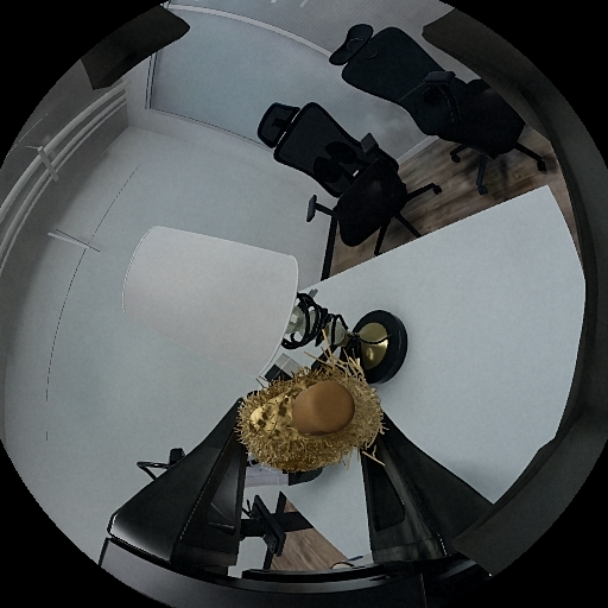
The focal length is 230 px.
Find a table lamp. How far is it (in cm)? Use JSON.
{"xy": [188, 305], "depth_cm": 19.6}
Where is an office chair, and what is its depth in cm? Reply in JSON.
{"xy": [461, 120], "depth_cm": 66.3}
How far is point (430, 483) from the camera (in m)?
0.040
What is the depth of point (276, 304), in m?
0.218
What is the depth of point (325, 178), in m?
1.433
